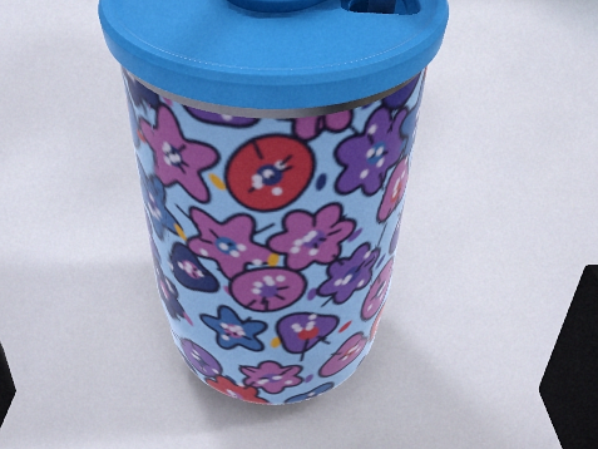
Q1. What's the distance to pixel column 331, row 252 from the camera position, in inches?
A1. Pixel column 331, row 252 lies at roughly 5.9 in from the camera.

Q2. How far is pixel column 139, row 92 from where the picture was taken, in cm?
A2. From where the picture was taken, pixel column 139, row 92 is about 13.2 cm away.

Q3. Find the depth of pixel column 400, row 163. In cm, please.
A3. The camera sees pixel column 400, row 163 at a depth of 14.9 cm.

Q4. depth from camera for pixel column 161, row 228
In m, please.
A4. Pixel column 161, row 228 is at a depth of 0.159 m.

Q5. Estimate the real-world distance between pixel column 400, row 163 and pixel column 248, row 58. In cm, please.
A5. From pixel column 400, row 163 to pixel column 248, row 58 it is 4.9 cm.

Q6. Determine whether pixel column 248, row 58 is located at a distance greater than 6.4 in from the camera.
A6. no

